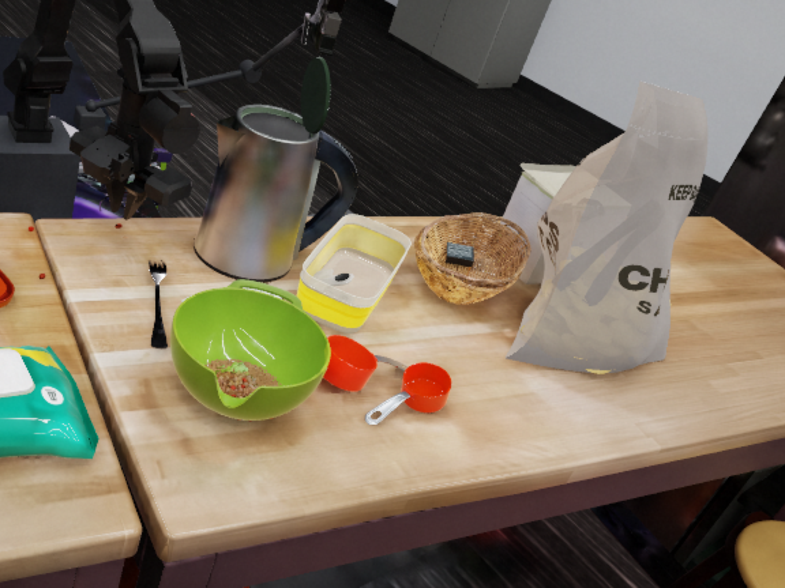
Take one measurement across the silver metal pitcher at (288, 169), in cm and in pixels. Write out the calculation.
Real size: about 21.3 cm
Opposite edges: (219, 156), (358, 184)
Apparent size = sqrt((358 - 219)^2 + (184 - 156)^2) = 142 px
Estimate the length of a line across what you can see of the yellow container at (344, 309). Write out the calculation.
Real size: about 11.8 cm
Opposite edges: (313, 251), (385, 291)
Apparent size = sqrt((385 - 313)^2 + (291 - 251)^2) = 82 px
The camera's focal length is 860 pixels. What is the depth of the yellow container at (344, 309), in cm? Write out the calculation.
Depth = focal length * real size / apparent size = 860 * 11.8 / 82 = 123.8 cm
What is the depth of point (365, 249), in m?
1.374
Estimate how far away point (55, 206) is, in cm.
148.6
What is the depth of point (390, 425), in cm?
105.9
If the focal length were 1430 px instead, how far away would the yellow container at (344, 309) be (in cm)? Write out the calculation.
Depth = focal length * real size / apparent size = 1430 * 11.8 / 82 = 205.8 cm
